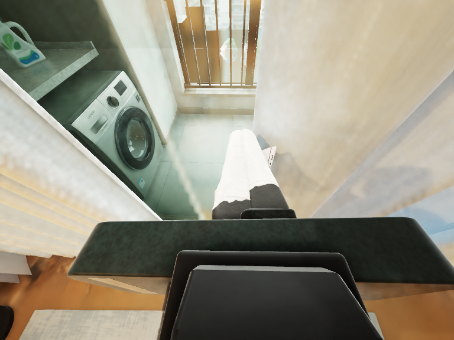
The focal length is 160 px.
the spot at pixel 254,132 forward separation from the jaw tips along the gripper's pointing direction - 24 mm
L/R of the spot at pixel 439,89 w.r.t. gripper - right
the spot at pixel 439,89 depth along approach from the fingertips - 39 mm
